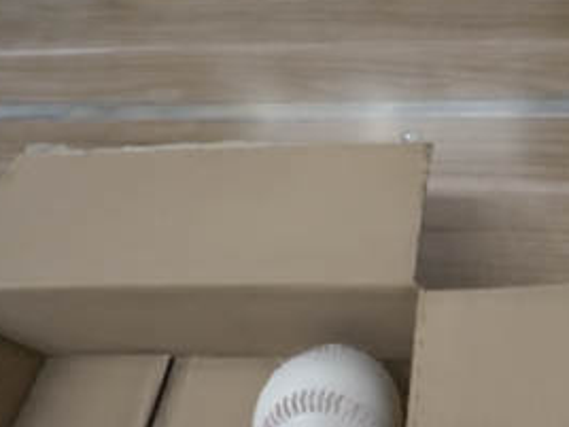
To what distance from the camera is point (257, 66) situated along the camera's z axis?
51.9 cm

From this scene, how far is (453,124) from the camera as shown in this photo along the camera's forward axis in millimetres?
381

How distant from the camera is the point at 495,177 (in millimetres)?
337

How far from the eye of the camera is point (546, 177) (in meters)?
0.319

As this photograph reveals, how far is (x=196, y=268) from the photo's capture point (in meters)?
0.262

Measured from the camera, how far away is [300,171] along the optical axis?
28.6 cm

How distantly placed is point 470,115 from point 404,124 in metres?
0.057

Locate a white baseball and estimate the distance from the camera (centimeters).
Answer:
(321,417), 21.3 centimeters

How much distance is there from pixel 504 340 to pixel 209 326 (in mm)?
176

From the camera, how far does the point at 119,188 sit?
33.1 centimetres

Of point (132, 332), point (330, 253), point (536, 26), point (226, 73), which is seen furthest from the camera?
point (226, 73)

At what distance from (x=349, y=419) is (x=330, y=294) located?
0.184ft

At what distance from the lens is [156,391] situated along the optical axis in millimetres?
340

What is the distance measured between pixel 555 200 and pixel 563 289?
16.3cm

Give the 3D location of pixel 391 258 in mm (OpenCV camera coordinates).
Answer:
(51, 21, 220)

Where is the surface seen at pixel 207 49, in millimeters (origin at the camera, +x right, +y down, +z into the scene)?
(-73, -176, 568)

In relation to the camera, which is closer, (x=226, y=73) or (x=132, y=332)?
(x=132, y=332)
